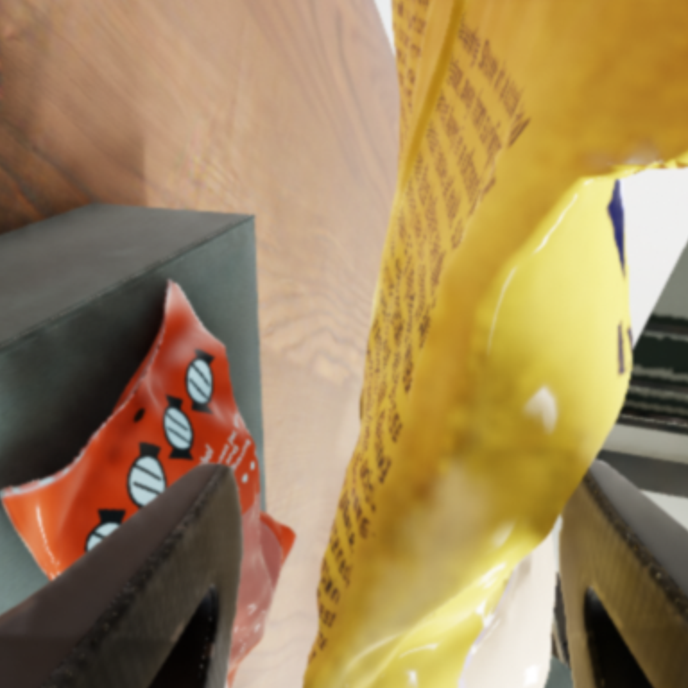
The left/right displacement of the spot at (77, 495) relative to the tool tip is 3.6 inches to the left.
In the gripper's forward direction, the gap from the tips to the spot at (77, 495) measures 3.5 inches.
